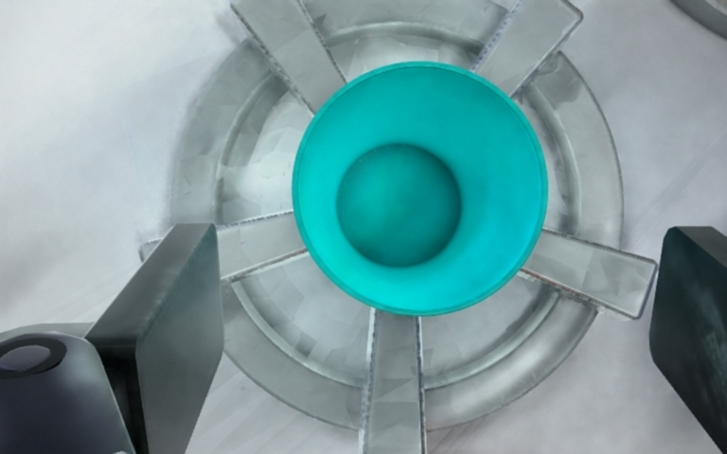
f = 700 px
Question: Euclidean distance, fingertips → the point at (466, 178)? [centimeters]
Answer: 7.9

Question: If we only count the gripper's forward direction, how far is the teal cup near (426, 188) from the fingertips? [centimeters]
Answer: 8.7

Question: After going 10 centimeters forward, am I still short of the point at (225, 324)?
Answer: No

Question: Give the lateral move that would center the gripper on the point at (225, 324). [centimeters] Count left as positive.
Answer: +5.1

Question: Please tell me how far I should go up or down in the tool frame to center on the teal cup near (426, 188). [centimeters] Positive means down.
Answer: +1.2

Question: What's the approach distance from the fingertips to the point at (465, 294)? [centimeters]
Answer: 2.2

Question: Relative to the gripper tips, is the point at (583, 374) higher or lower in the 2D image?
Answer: Lower

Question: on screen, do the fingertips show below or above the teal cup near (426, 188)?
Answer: Below

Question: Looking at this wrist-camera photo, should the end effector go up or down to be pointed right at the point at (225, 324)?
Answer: down

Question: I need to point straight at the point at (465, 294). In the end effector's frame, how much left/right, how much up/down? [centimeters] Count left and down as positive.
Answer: [-0.8, +1.4]

